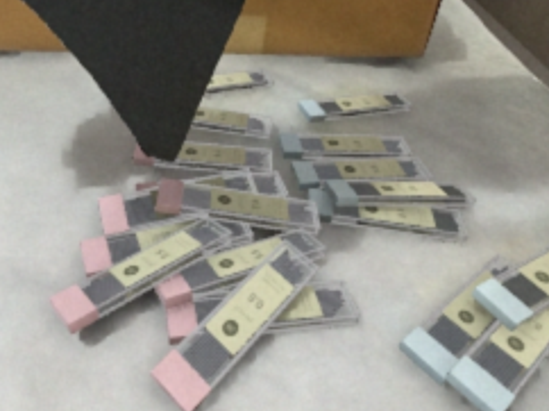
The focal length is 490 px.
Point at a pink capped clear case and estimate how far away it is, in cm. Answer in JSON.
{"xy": [103, 284], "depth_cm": 18.3}
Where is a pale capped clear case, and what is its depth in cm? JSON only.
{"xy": [491, 387], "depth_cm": 16.3}
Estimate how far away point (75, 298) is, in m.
0.177
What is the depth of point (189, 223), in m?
0.221
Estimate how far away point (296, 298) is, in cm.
19.2
